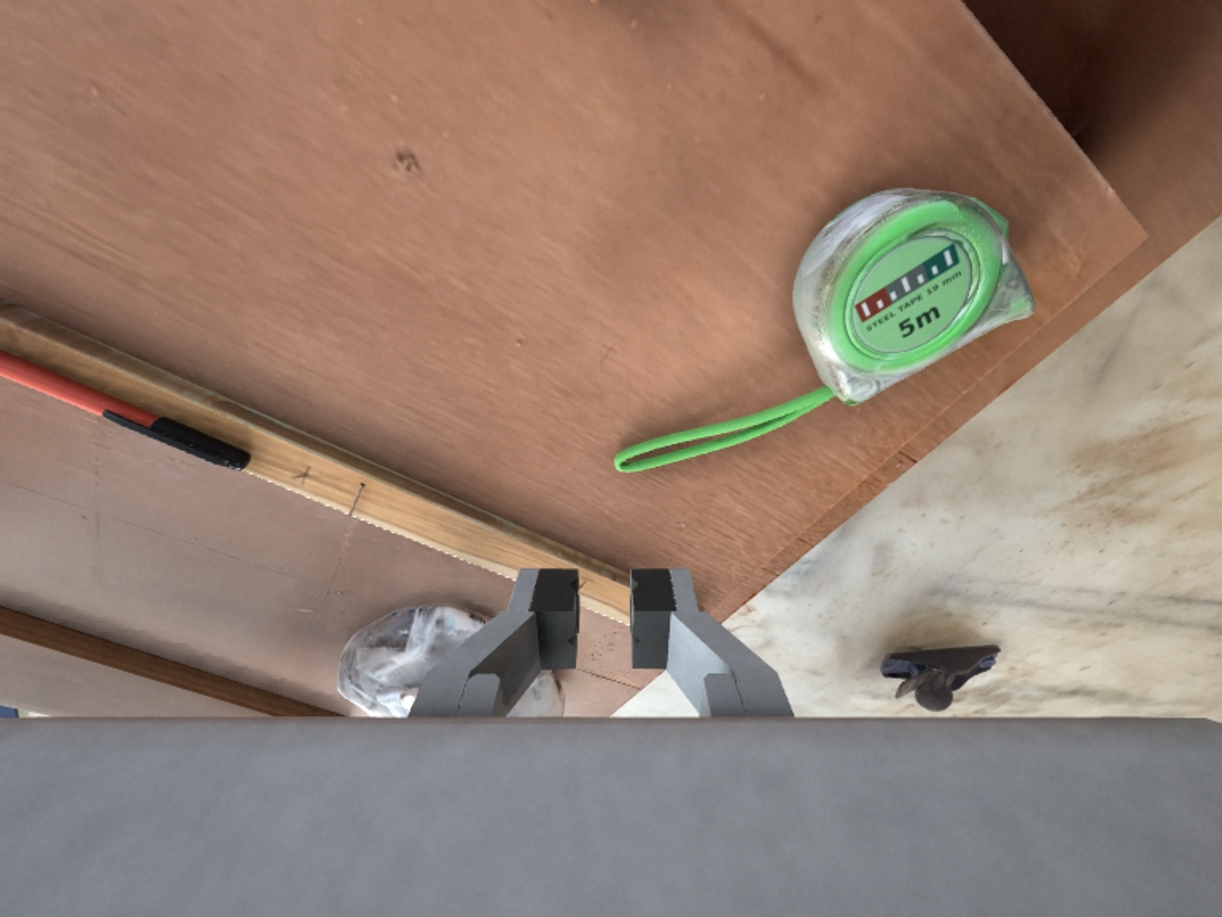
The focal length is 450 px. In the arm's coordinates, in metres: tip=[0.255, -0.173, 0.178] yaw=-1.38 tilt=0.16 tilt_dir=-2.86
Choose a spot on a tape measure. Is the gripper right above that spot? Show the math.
Tape measure: pixel (934, 274)
Spot straight below the gripper: (604, 399)
Gap right in the picture ~ 0.111 m
Gap up in the picture ~ 0.062 m
Picture right, in the arm's axes = (cos(yaw), sin(yaw)) = (cos(-1.38), sin(-1.38)) = (0.190, -0.982)
Picture up, in the arm's axes = (-sin(yaw), cos(yaw)) = (0.982, 0.190)
Move = gap right * picture right + gap up * picture up = 0.111 * (0.190, -0.982) + 0.062 * (0.982, 0.190) = (0.082, -0.097) m
New position = tip + move = (0.255, -0.173) + (0.082, -0.097) = (0.337, -0.270) m
Length of the move = sqrt(0.082**2 + (-0.097)**2) = 0.127 m
Lined up (within 0.02 m)? 0.127 >= 0.02, so no
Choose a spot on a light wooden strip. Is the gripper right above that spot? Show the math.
Light wooden strip: pixel (56, 347)
Spot straight below the gripper: (604, 399)
Gap right in the picture ~ -0.218 m
Gap up in the picture ~ 0.031 m
Picture right, in the arm's axes = (cos(yaw), sin(yaw)) = (cos(-1.38), sin(-1.38)) = (0.190, -0.982)
Picture up, in the arm's axes = (-sin(yaw), cos(yaw)) = (0.982, 0.190)
Move = gap right * picture right + gap up * picture up = -0.218 * (0.190, -0.982) + 0.031 * (0.982, 0.190) = (-0.011, 0.220) m
New position = tip + move = (0.255, -0.173) + (-0.011, 0.220) = (0.244, 0.047) m
Length of the move = sqrt((-0.011)**2 + 0.220**2) = 0.220 m
Lined up (within 0.02 m)? 0.220 >= 0.02, so no
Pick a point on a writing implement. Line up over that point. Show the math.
Writing implement: pixel (172, 437)
Spot straight below the gripper: (604, 399)
Gap right in the picture ~ -0.184 m
Gap up in the picture ~ -0.005 m
Picture right, in the arm's axes = (cos(yaw), sin(yaw)) = (cos(-1.38), sin(-1.38)) = (0.190, -0.982)
Picture up, in the arm's axes = (-sin(yaw), cos(yaw)) = (0.982, 0.190)
Move = gap right * picture right + gap up * picture up = -0.184 * (0.190, -0.982) + (-0.005) * (0.982, 0.190) = (-0.040, 0.180) m
New position = tip + move = (0.255, -0.173) + (-0.040, 0.180) = (0.215, 0.007) m
Length of the move = sqrt((-0.040)**2 + 0.180**2) = 0.184 m
Lined up already (within 0.02 m)? 0.184 >= 0.02, so no
